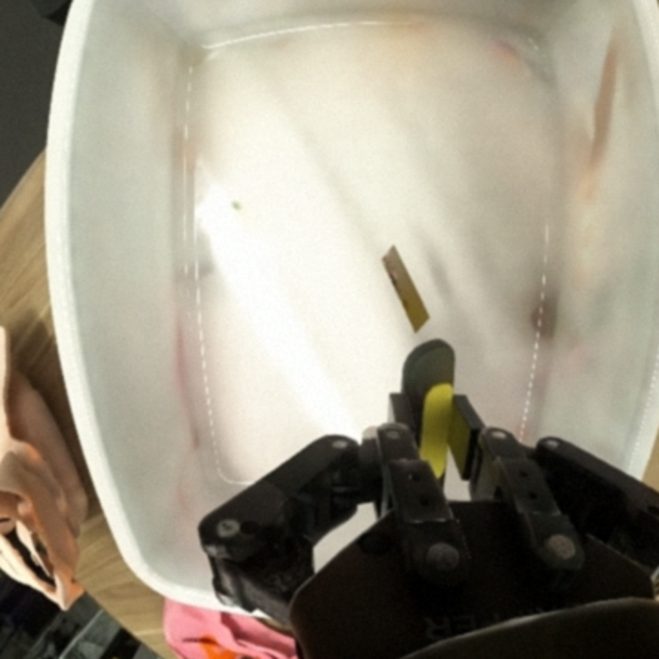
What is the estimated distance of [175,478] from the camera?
21.5 cm

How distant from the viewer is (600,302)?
156 mm

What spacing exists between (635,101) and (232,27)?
22.1cm

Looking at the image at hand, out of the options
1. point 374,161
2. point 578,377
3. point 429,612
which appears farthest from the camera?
point 374,161

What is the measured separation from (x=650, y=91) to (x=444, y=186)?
0.124 m

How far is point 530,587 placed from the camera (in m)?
0.057

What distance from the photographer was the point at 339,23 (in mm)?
186

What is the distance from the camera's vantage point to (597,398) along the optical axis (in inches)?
6.10

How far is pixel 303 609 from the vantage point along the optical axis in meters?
0.057

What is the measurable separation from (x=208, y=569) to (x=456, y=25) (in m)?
0.355

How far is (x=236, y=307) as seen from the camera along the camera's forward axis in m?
0.231

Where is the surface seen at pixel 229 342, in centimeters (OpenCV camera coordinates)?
(-6.3, 0.7, 23.6)

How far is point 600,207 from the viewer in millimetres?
151

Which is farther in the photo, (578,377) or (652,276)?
(578,377)

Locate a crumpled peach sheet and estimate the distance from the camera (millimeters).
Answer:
[49,500], 215 millimeters

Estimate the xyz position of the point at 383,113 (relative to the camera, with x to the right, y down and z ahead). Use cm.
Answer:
(2.9, -12.5, 19.8)

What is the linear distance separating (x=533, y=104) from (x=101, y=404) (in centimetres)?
28.5

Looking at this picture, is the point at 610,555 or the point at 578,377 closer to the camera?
the point at 610,555
